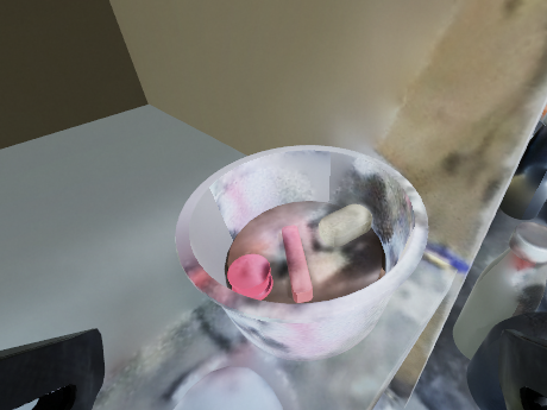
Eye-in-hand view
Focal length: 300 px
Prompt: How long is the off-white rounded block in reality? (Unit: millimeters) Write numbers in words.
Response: Twenty-six millimetres

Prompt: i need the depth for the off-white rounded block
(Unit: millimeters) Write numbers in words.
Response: One hundred forty millimetres

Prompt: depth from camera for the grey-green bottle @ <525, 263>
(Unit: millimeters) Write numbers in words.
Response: Two hundred twenty-eight millimetres

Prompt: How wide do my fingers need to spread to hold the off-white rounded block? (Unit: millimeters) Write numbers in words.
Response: Sixteen millimetres

